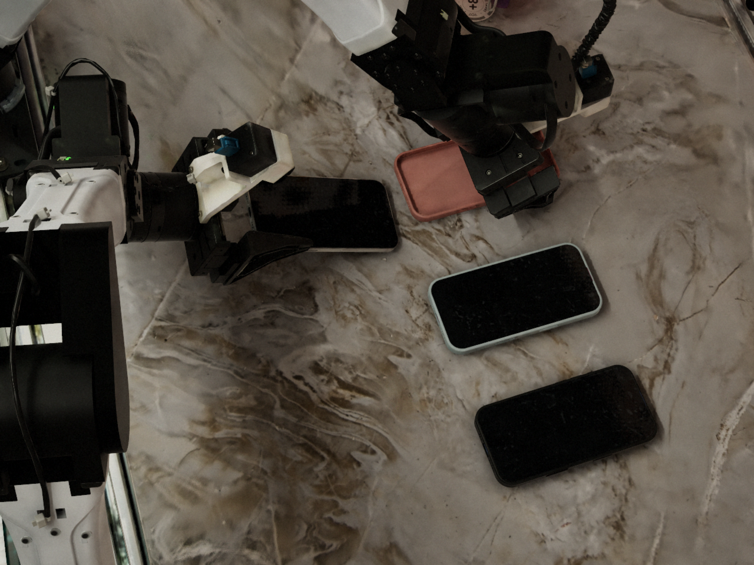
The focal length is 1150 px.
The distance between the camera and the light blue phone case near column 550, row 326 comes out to 1031 millimeters.
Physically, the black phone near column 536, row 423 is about 145 millimeters in length.
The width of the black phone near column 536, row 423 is 69 millimeters.
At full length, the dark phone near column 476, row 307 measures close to 145 millimeters.
